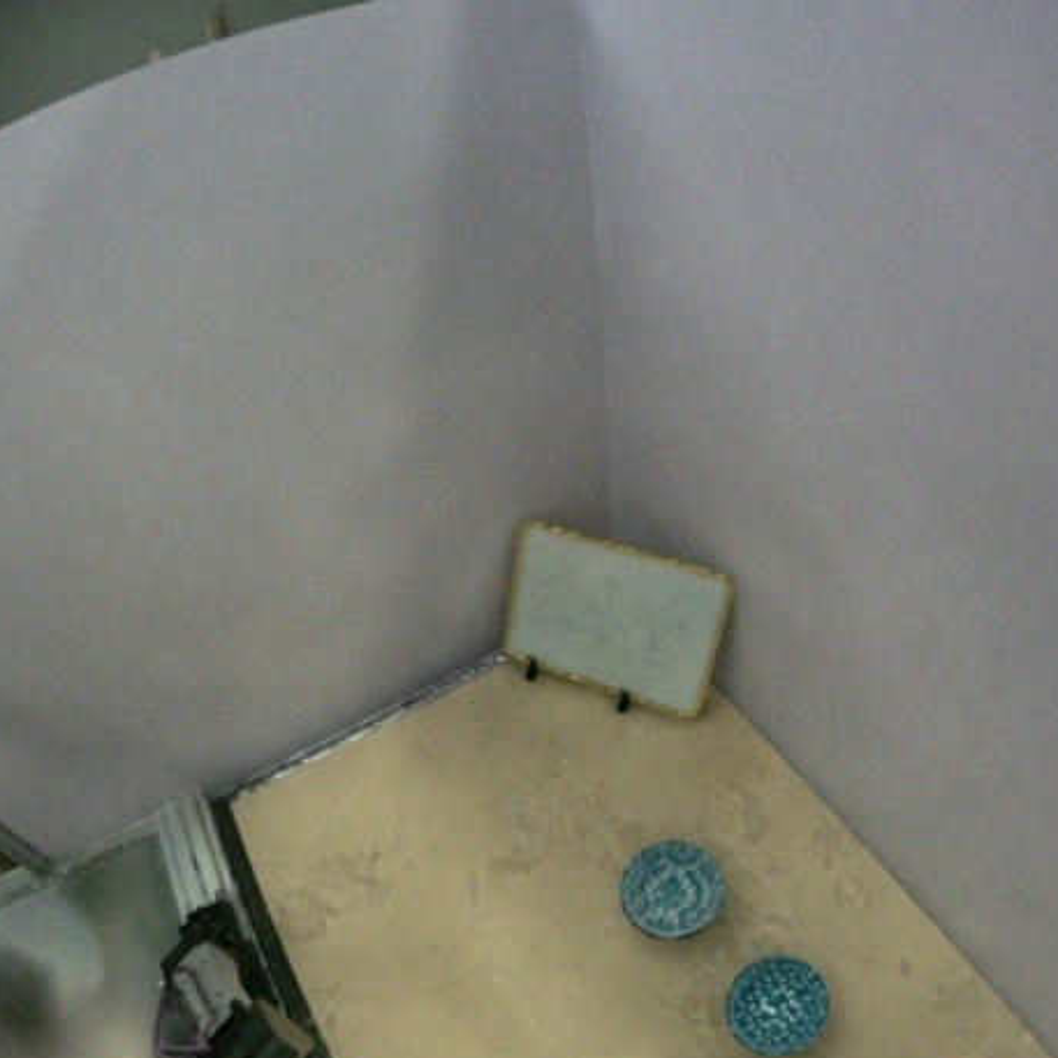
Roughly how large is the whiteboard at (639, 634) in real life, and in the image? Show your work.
True size ≈ 30.7 cm
Edges: (509, 597), (715, 656)
Size in the image = √((715 - 509)² + (656 - 597)²) = 214 px
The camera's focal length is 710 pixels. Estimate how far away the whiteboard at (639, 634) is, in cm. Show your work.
Depth = focal length · true size / size in the image = 710 · 30.7 / 214 = 101.9 cm
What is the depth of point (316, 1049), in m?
0.708
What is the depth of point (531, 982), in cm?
73.8
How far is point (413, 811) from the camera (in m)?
0.922
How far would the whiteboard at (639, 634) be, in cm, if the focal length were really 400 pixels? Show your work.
Depth = focal length · true size / size in the image = 400 · 30.7 / 214 = 57.4 cm
